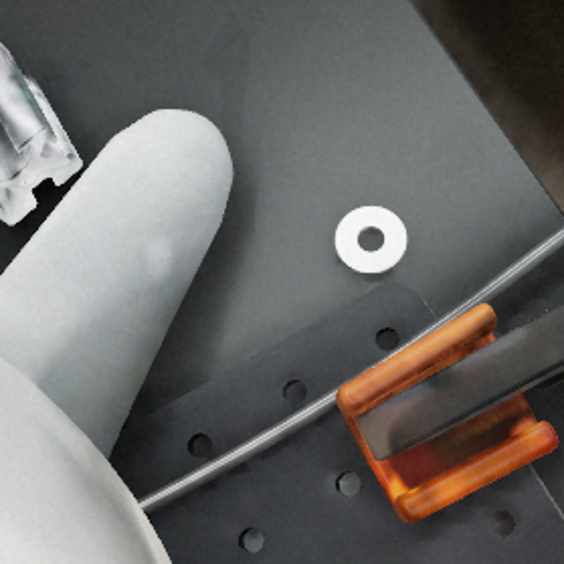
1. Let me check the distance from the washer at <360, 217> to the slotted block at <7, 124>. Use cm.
8.9 cm.
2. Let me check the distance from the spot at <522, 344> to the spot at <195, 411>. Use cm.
7.8 cm.
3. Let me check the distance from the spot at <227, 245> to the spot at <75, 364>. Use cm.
6.6 cm.
